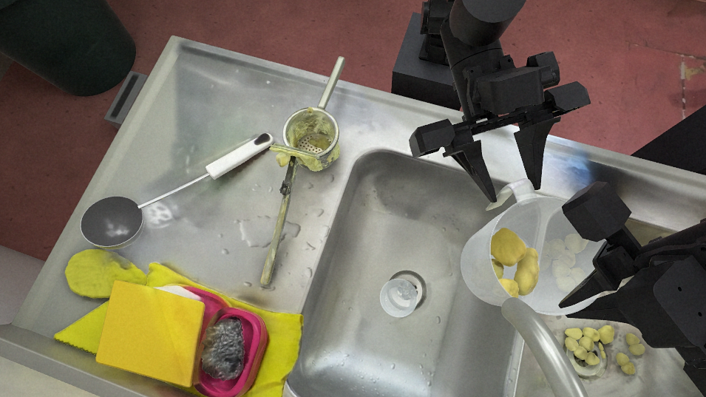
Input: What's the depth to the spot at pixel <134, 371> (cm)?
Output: About 51.3cm.
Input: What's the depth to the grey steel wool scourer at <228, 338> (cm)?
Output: About 53.7cm.
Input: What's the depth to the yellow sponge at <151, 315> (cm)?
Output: About 53.9cm.
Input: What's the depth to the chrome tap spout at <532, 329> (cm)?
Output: About 23.2cm.
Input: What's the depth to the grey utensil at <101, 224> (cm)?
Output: About 62.0cm.
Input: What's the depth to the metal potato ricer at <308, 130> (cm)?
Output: About 66.6cm.
